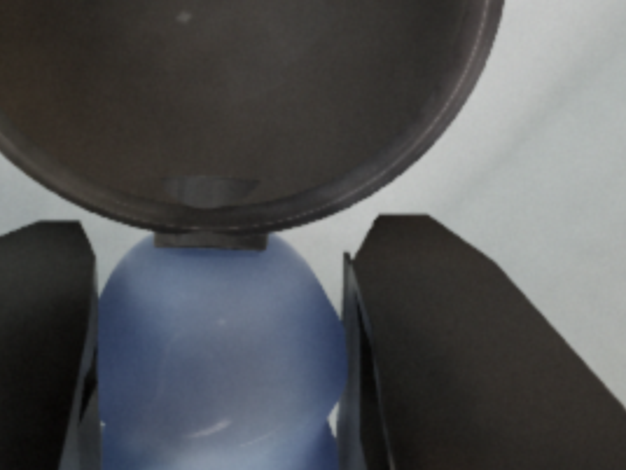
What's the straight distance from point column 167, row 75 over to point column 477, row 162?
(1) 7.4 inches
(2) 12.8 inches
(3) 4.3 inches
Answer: (3) 4.3 inches
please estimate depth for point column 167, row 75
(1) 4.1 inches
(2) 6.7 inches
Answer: (1) 4.1 inches
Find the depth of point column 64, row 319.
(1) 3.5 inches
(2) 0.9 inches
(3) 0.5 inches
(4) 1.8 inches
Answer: (1) 3.5 inches
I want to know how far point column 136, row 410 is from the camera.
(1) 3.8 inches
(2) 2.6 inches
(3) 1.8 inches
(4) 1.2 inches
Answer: (1) 3.8 inches
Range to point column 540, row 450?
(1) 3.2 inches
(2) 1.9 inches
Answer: (1) 3.2 inches
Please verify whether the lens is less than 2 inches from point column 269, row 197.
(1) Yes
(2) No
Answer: (2) No
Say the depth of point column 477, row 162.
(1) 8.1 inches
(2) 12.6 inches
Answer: (1) 8.1 inches
